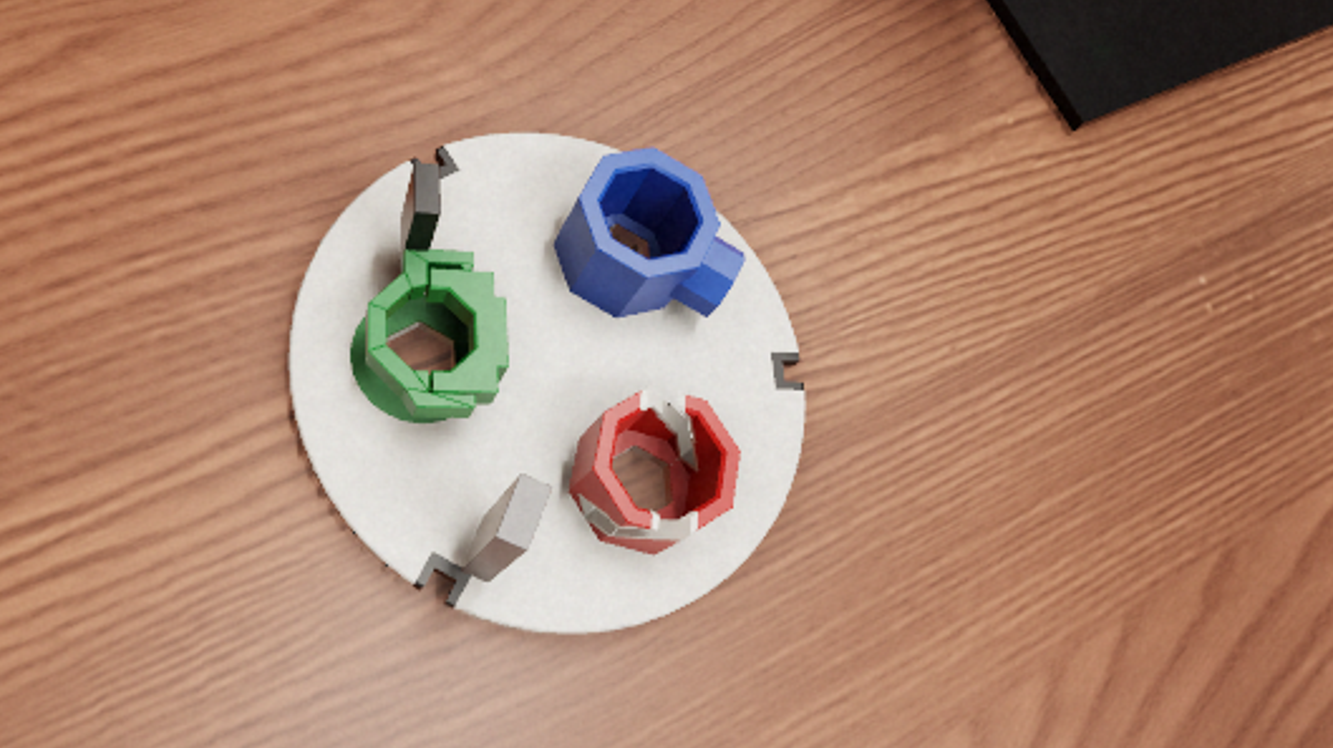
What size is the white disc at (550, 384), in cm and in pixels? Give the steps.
Real span ≈ 14.8 cm
Endpoints: (290, 384), (803, 384)
Apparent span = 803 - 290 = 513 px
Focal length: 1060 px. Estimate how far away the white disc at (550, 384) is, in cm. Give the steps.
Distance from the camera = focal length * real span / apparent span = 1060 * 14.8 / 513 = 30.6 cm
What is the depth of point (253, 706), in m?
0.256
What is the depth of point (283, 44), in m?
0.318
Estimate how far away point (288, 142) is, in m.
0.308
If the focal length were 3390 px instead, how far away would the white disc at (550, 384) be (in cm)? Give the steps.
Distance from the camera = focal length * real span / apparent span = 3390 * 14.8 / 513 = 97.8 cm
